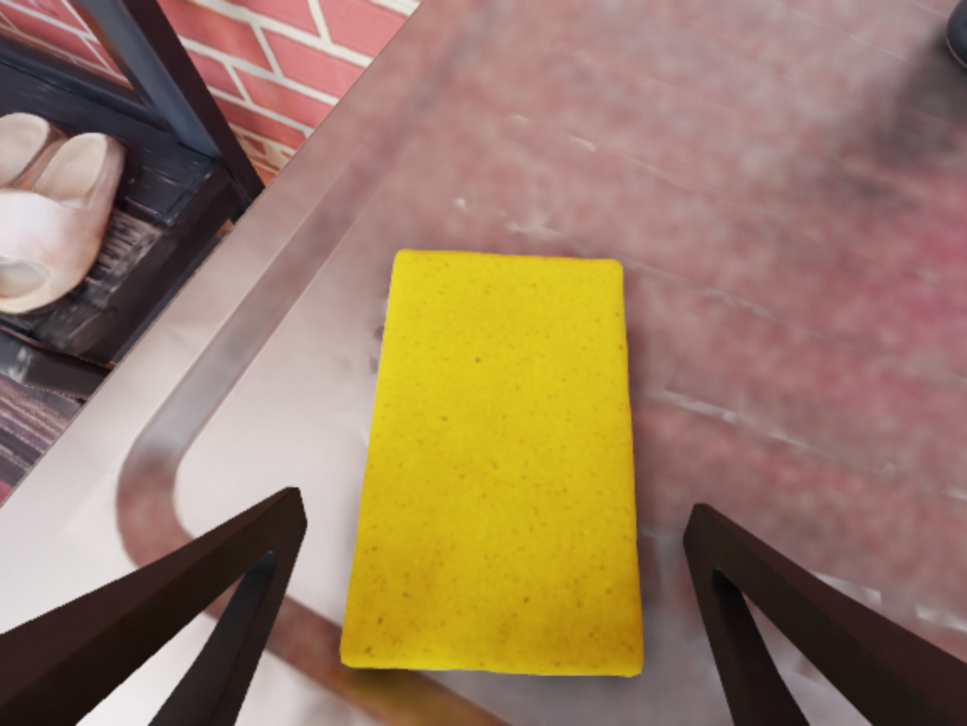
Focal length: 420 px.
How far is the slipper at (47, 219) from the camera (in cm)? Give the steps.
Physical span ≈ 26.8 cm
Edges: (5, 307), (90, 132)
Span in pixels = √((90 - 5)² + (307 - 132)²) = 195 px
Distance from the camera = focal length × physical span / span in pixels = 420 × 26.8 / 195 = 57.7 cm
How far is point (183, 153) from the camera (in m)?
0.622
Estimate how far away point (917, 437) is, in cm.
13.6
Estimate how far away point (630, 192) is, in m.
0.163
